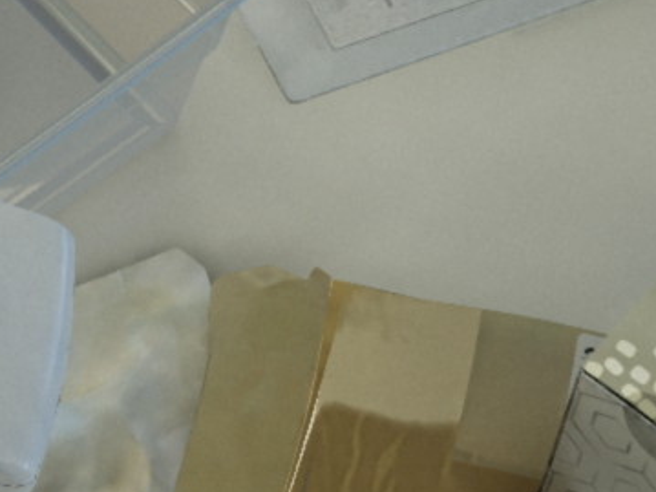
Input: Which would the camera see as farther away: point [287, 476] or point [320, 53]?
Output: point [320, 53]
Input: Quick one: depth of point [285, 176]? [cm] Roughly is fine.
Output: 94
Input: From where this photo was taken, how far away is point [435, 375]? [cm] Roughly is fine.
Output: 85
Input: In this picture, how far from the camera is point [329, 19]? [cm] Roughly is fine.
Output: 98
Input: I'd like the distance from the camera to point [638, 275]. [cm] Roughly is fine.
Output: 94
